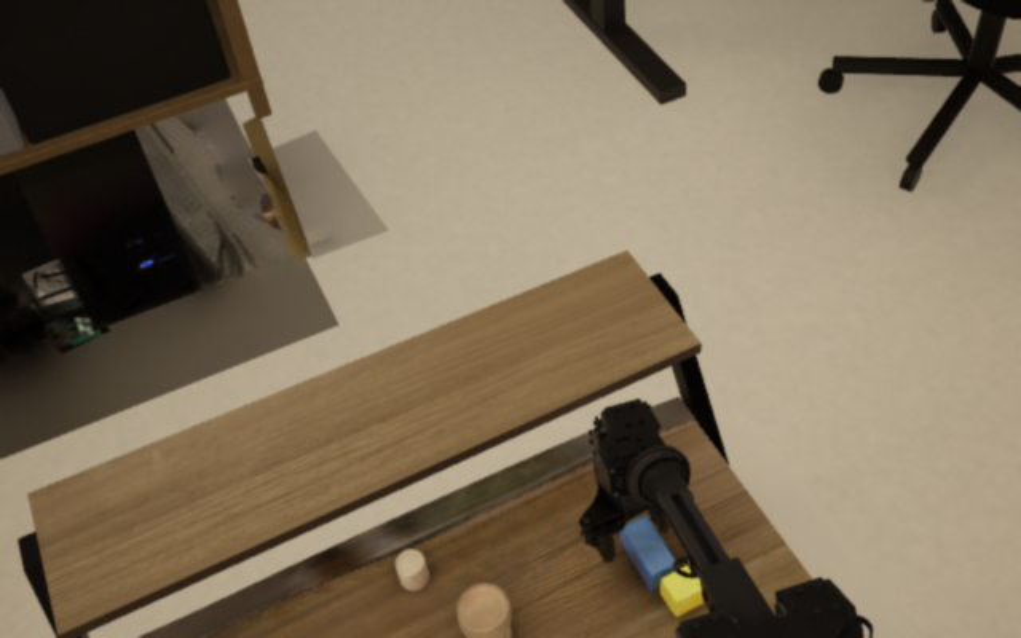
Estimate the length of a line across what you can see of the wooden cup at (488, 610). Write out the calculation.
Actual size: about 4.9 cm
Edges: (456, 610), (510, 610)
Size in the image = 510 - 456 = 54 px
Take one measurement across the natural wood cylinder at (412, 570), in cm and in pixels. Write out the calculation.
Actual size: about 4.1 cm
Edges: (406, 550), (419, 589)
Size in the image = sqrt((419 - 406)^2 + (589 - 550)^2) = 41 px
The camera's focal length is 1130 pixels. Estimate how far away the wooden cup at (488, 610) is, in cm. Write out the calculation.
Distance from the camera = focal length * actual size / size in the image = 1130 * 4.9 / 54 = 102.5 cm
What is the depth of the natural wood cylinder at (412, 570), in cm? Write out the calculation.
Distance from the camera = focal length * actual size / size in the image = 1130 * 4.1 / 41 = 113.0 cm
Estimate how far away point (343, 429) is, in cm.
106.7
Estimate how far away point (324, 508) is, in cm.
101.1
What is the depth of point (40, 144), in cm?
199.0
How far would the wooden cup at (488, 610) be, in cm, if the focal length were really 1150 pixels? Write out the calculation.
Distance from the camera = focal length * actual size / size in the image = 1150 * 4.9 / 54 = 104.4 cm
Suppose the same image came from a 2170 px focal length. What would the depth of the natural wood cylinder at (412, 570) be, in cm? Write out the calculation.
Distance from the camera = focal length * actual size / size in the image = 2170 * 4.1 / 41 = 217.0 cm
